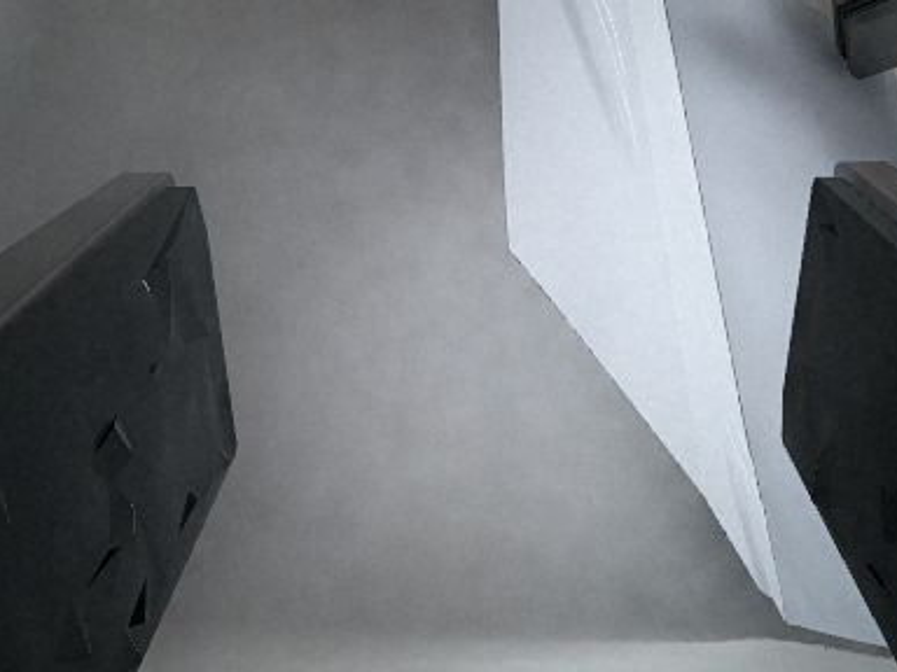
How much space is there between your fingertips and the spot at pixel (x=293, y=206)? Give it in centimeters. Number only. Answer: 7.8
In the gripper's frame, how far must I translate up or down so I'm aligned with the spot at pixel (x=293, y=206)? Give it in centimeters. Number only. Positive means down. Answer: 1.2
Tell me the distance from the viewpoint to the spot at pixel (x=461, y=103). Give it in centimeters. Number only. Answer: 18.2
